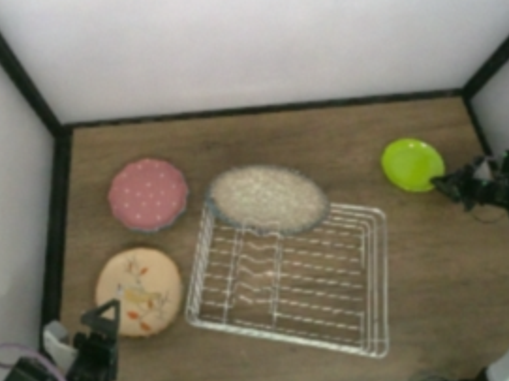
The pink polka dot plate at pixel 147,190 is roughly 7.5 inches across.
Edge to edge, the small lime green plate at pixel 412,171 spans 5.4 inches.
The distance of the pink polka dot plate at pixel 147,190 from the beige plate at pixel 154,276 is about 8.6 inches.
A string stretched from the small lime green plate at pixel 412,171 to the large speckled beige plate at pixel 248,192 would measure 18.9 inches.
